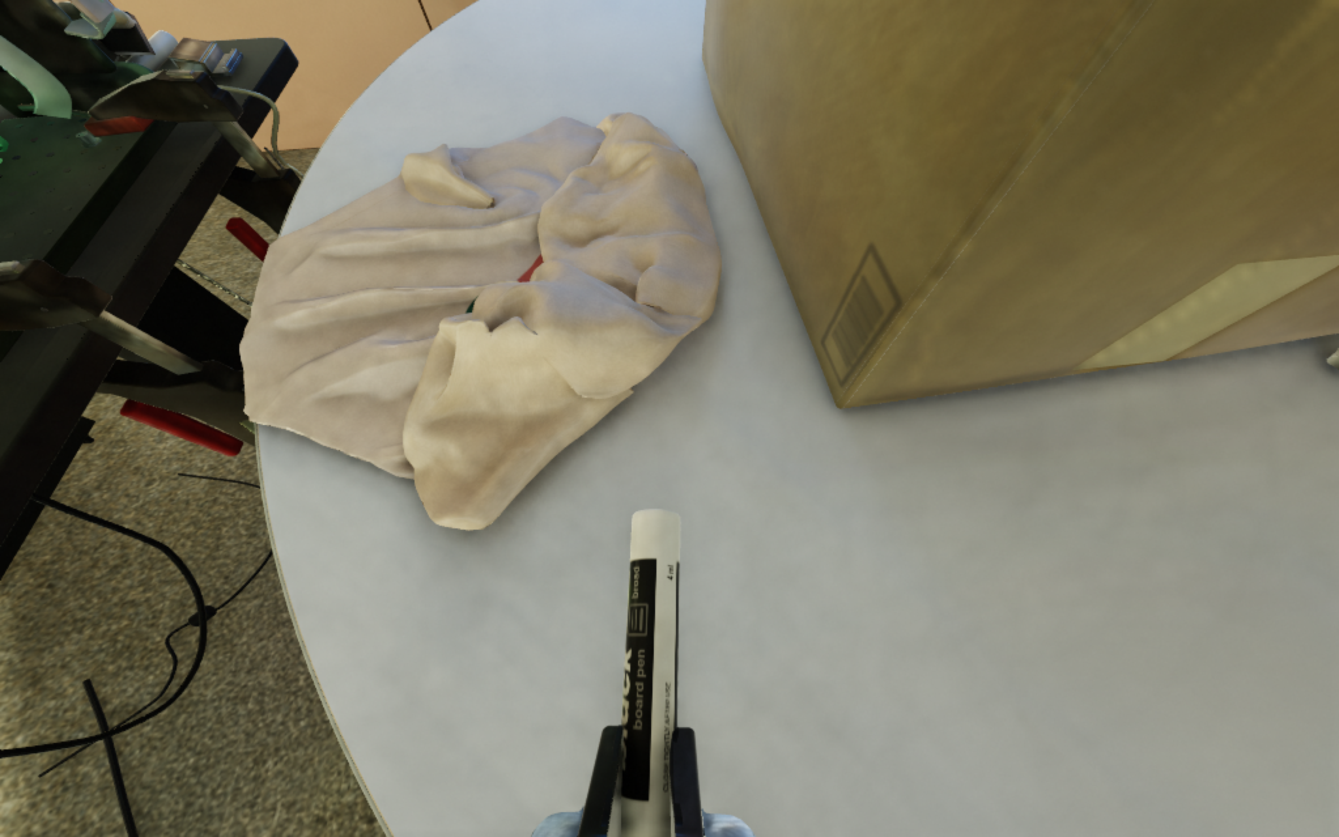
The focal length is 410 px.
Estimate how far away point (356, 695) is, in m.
0.193
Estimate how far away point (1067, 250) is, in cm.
16.2
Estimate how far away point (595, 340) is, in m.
0.222
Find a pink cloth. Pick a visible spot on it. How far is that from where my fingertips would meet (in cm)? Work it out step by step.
Where the fingertips would meet: pixel (648, 755), depth: about 12.7 cm
Pink cloth: pixel (453, 349), depth: about 23.5 cm
Ahead = object depth - fingertip depth = 23.5 - 12.7 = 10.8 cm
Right of the fingertips: about -11.7 cm
Down from the fingertips: about -14.3 cm
Straight-line distance = sqrt(ahead^2 + right^2 + down^2) = sqrt(10.8^2 + (-11.7)^2 + (-14.3)^2) = 21.4 cm
